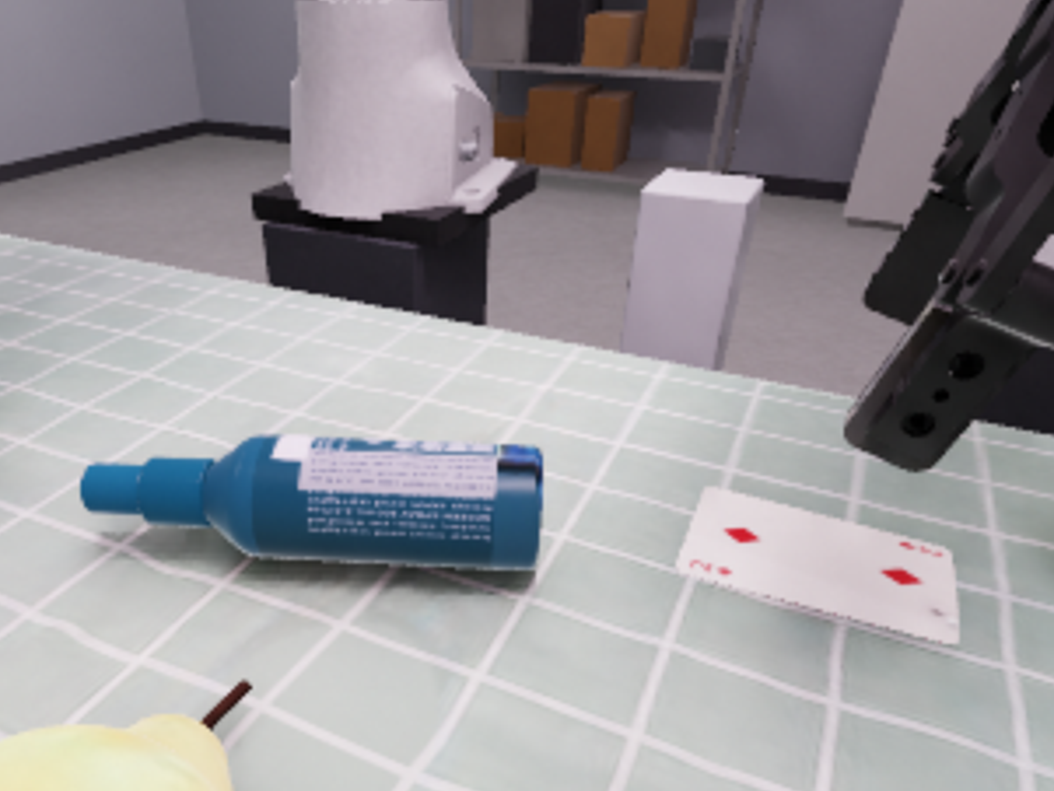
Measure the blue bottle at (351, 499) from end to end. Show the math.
Actual size ≈ 13.4 cm
Edges: (137, 488), (542, 509)
Size in pixels = sqrt((542 - 137)^2 + (509 - 488)^2) = 406 px
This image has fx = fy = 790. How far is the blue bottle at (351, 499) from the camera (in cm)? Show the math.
Depth = focal length * actual size / size in pixels = 790 * 13.4 / 406 = 26.1 cm
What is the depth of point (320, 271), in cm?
63.8
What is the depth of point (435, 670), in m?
0.238
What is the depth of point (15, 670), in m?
0.238
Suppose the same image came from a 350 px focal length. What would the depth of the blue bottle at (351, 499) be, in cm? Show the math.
Depth = focal length * actual size / size in pixels = 350 * 13.4 / 406 = 11.6 cm
